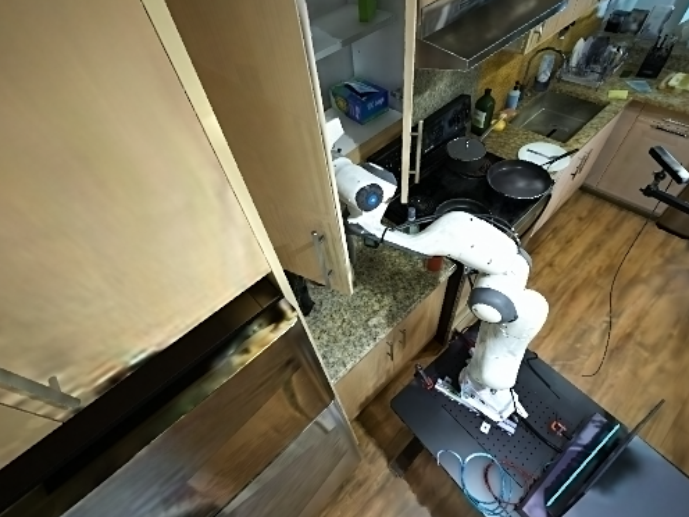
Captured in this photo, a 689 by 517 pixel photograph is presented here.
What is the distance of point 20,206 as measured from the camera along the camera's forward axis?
32.2 centimetres

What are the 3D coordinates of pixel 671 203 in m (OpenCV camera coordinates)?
(1.112, -0.186, 1.153)

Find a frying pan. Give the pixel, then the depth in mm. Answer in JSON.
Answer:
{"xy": [504, 177], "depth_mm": 1857}

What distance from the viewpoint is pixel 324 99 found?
4.329 feet

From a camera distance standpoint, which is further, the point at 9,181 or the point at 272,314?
the point at 272,314

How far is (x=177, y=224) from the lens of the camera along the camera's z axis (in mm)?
441

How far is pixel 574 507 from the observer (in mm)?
1031

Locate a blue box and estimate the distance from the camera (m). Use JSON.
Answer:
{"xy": [364, 103], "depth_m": 1.207}

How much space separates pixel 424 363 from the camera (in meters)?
2.273

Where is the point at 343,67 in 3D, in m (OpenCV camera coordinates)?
(-0.002, -0.727, 1.300)

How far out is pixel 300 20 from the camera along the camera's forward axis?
1.336 ft

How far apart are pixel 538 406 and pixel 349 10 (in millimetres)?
1571

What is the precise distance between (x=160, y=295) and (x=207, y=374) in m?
0.168

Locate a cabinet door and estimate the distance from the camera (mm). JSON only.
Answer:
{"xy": [409, 42], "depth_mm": 722}

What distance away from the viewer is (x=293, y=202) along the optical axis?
696 mm

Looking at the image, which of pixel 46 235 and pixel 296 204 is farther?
pixel 296 204

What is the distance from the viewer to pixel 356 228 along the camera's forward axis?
2.813ft

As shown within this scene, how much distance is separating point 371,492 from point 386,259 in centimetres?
130.1

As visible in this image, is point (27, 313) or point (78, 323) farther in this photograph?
point (78, 323)

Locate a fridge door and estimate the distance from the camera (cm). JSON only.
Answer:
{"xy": [268, 394], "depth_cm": 68.7}

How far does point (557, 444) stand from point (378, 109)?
138.6 centimetres
